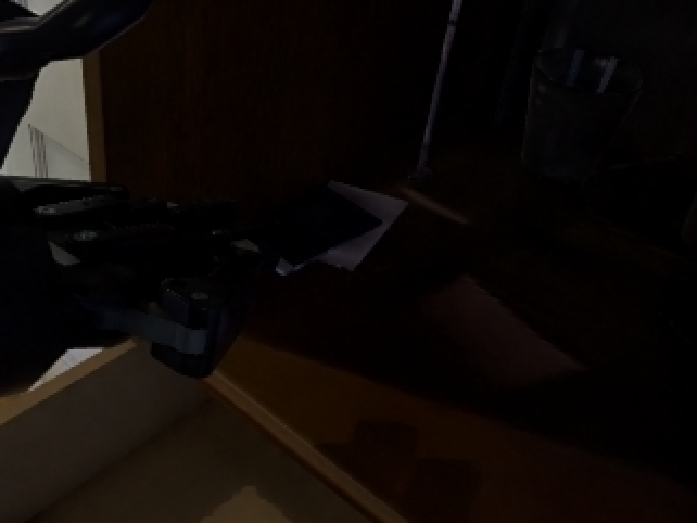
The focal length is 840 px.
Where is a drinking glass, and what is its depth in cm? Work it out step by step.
Pixel: (572, 122)
Edges: (573, 181), (592, 50)
Size in the image = √((592 - 573)² + (181 - 50)²) = 132 px
True size ≈ 9.4 cm
Distance = focal length · true size / size in the image = 840 · 9.4 / 132 = 59.8 cm
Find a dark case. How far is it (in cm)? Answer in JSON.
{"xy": [498, 79], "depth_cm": 62.1}
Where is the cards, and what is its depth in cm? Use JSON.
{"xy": [357, 215], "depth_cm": 54.2}
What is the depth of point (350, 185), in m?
0.578
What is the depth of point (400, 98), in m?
0.594
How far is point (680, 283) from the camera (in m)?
0.512
